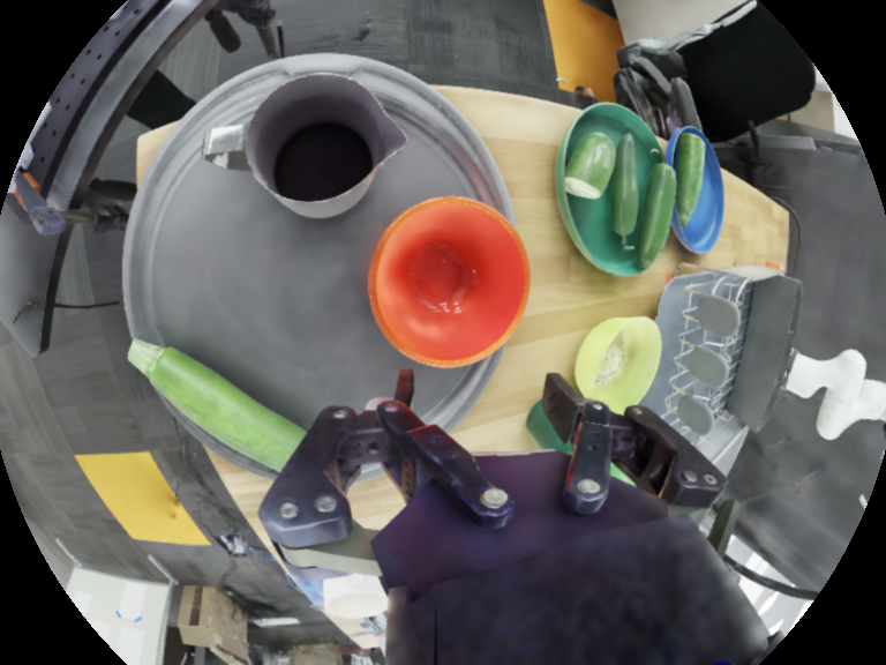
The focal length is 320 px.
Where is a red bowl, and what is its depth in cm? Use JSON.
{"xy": [463, 291], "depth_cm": 24.9}
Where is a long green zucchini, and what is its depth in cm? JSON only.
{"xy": [185, 373], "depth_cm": 17.1}
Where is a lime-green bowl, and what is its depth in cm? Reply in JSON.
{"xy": [646, 356], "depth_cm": 32.5}
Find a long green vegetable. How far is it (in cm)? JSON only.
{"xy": [650, 248], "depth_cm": 27.8}
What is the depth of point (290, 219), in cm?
19.7
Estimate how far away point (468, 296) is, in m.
0.25
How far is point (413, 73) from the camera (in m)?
0.79
